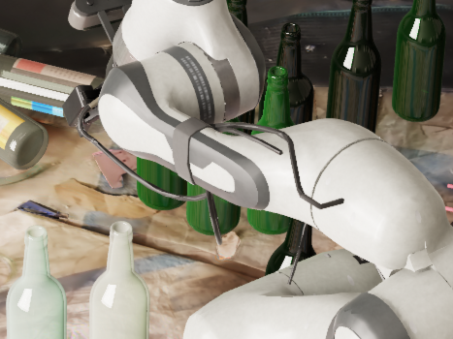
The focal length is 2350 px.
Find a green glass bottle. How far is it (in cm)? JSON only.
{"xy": [417, 40], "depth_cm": 332.9}
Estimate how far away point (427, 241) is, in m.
2.263
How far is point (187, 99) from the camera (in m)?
2.449
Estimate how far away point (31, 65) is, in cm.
333.8
